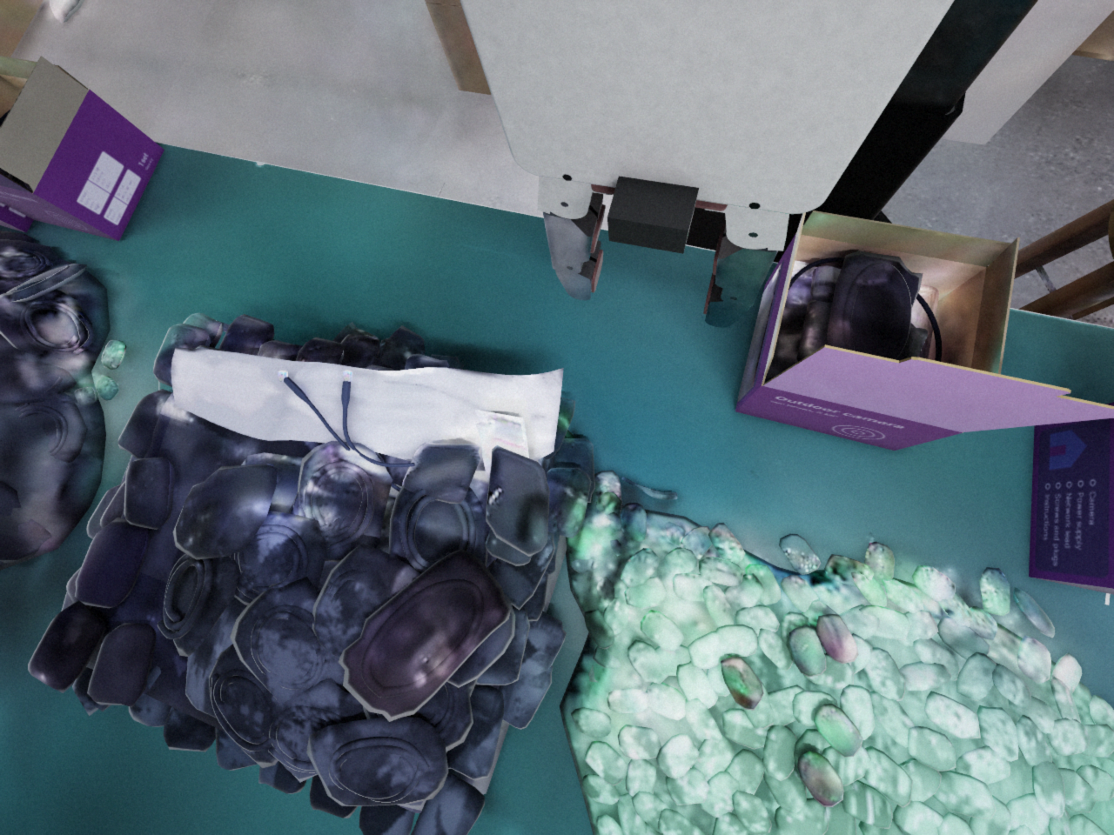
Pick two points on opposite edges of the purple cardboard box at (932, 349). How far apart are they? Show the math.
Physical span ≈ 19.8 cm
Endpoints: (920, 443), (948, 233)
Apparent span = √((948 − 920)² + (443 − 233)²) = 212 px
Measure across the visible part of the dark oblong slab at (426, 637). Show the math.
Physical span ≈ 8.0 cm
Endpoints: (389, 600), (457, 668)
Apparent span = √((457 − 389)² + (668 − 600)²) = 96 px
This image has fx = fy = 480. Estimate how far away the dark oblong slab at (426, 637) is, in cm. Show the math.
Distance = focal length × physical span ÷ apparent span = 480 × 8.0 ÷ 96 = 40.0 cm
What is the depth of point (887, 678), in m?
0.462
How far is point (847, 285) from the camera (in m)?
0.467
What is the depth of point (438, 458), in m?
0.443
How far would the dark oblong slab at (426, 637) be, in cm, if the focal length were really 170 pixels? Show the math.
Distance = focal length × physical span ÷ apparent span = 170 × 8.0 ÷ 96 = 14.2 cm
